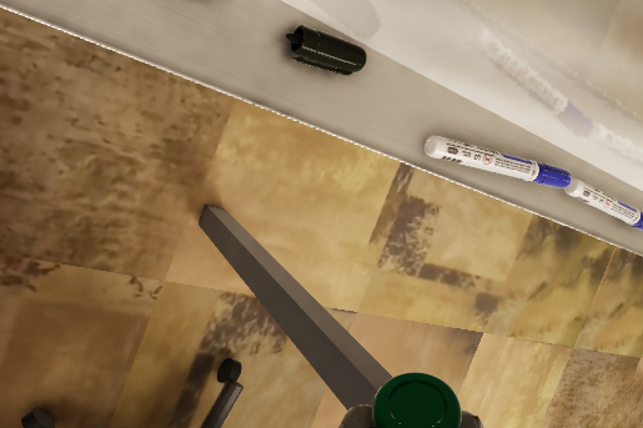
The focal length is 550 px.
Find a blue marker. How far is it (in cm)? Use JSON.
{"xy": [432, 145], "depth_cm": 35.5}
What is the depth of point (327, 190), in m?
1.292
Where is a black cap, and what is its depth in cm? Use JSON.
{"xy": [311, 44], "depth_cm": 28.6}
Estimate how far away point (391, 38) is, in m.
0.268
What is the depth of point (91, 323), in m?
1.080
